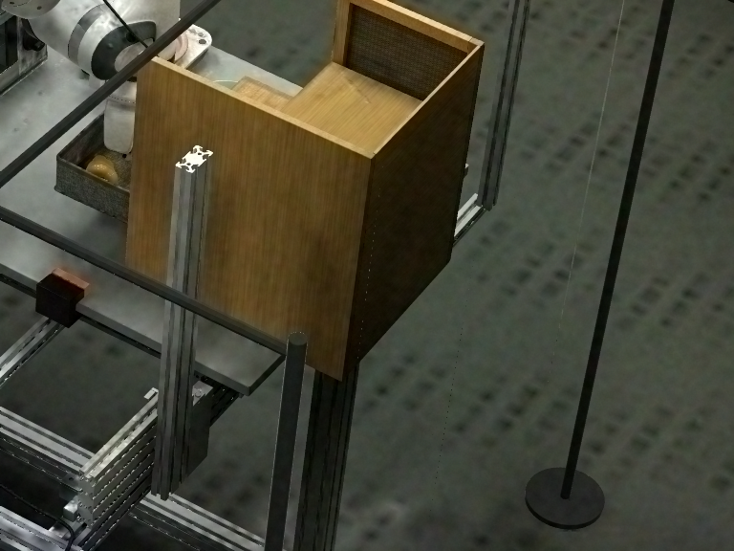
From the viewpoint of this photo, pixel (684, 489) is 519 centimeters away.
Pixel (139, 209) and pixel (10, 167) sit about 131 centimeters from each other.
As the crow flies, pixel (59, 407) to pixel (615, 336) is 105 centimeters.
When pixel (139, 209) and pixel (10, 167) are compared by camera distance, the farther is pixel (139, 209).
